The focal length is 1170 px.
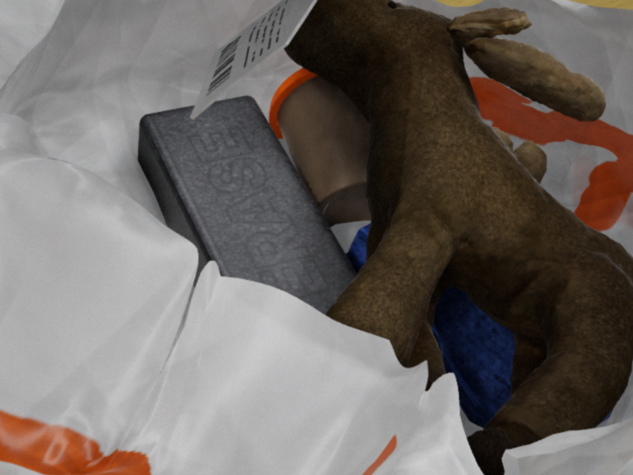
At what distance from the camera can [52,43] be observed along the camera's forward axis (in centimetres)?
42.8

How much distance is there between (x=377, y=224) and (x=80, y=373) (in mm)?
128

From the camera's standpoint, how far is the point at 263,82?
0.512 metres

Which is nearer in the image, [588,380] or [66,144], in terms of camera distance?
[588,380]

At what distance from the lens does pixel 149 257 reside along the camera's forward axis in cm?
32.7

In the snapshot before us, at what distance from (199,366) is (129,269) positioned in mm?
34

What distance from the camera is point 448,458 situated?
0.258 meters

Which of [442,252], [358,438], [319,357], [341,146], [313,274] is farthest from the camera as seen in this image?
[341,146]

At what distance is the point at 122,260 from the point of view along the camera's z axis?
1.063 feet

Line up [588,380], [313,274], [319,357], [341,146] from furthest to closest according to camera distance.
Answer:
[341,146], [313,274], [588,380], [319,357]

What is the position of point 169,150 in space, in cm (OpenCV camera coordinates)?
(-5.6, -3.4, 44.8)

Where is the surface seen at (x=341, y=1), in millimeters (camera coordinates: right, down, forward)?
(9, -86, 426)

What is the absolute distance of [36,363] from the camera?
31.4 centimetres

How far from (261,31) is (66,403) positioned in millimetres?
113

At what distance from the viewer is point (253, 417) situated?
0.304 meters

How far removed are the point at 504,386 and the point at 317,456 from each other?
0.456 ft

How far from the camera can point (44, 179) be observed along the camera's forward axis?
320mm

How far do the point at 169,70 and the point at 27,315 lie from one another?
21.1cm

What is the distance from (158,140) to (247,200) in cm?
4.5

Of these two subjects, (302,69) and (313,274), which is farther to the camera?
(302,69)

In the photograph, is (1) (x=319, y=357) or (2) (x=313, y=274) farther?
(2) (x=313, y=274)

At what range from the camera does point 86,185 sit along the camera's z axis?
0.323 m

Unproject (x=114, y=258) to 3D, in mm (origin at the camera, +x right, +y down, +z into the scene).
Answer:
(-56, 6, 323)
